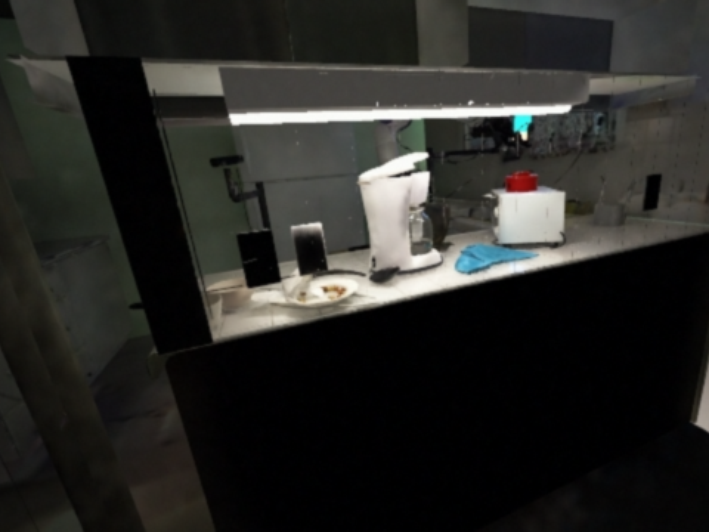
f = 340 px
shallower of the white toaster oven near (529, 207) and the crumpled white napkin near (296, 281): the crumpled white napkin
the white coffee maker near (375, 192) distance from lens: 96.2 centimetres
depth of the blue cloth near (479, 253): 109.7 centimetres
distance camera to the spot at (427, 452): 100.2 centimetres
